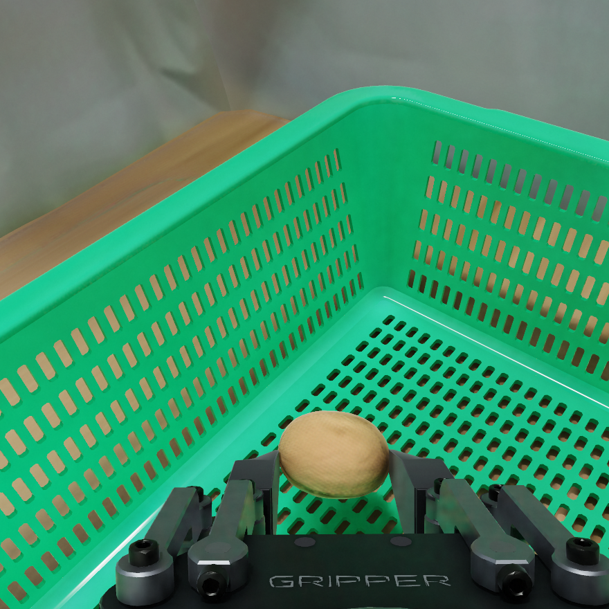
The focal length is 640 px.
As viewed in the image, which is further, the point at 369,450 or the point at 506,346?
the point at 506,346

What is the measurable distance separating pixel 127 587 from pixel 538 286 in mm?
233

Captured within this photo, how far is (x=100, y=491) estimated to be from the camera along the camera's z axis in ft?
0.78

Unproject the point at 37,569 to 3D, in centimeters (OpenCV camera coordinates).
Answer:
(-9.5, 9.4, 22.7)

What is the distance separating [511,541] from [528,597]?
10 millimetres

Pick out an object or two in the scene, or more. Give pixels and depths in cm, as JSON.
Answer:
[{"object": "green plastic basket", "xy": [401, 150], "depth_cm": 30.5}]

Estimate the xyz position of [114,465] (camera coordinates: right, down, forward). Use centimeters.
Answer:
(-7.2, 6.1, 24.1)

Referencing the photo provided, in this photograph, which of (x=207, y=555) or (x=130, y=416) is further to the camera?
(x=130, y=416)

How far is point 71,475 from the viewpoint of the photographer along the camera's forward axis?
0.23 meters

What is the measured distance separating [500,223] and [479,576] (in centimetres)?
20.2

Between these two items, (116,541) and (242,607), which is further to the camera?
(116,541)

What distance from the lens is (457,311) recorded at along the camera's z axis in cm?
32.5

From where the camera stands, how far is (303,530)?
0.828ft

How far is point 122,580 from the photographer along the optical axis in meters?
0.11

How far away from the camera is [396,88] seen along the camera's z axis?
0.30 m

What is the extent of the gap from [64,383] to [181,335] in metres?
0.05

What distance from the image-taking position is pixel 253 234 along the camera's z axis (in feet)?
0.86

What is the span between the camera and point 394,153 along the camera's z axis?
1.009ft
